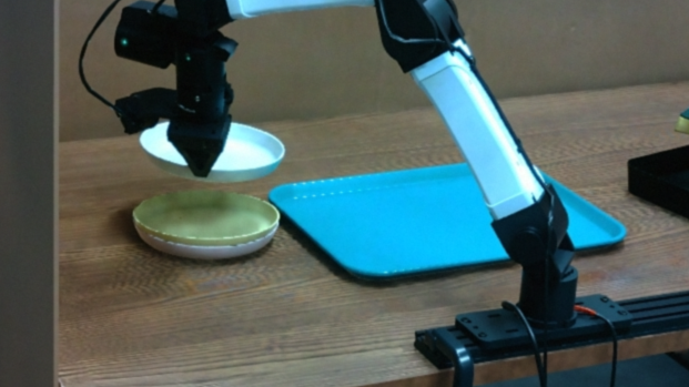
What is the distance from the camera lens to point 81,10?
2.480 meters

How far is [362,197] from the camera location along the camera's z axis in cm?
235.9

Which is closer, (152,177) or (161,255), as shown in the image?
(161,255)

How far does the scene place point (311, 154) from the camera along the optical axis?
251.2 cm

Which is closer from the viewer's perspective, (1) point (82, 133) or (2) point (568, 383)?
(1) point (82, 133)

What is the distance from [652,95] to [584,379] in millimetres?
829

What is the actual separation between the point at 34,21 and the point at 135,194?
66.0 centimetres

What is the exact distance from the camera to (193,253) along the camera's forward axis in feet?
6.985

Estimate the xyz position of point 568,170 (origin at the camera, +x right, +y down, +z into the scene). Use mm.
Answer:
(323, -34, 2519)

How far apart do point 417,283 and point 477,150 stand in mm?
259

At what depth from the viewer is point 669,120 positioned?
275.6 cm

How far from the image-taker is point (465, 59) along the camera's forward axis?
190.9 centimetres

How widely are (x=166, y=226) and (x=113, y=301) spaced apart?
0.685 ft

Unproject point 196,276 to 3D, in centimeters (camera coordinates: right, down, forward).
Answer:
(-17.8, 10.0, 209.8)

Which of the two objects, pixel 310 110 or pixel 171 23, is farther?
pixel 310 110

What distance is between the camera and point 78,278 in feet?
6.793

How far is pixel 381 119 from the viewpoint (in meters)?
2.675
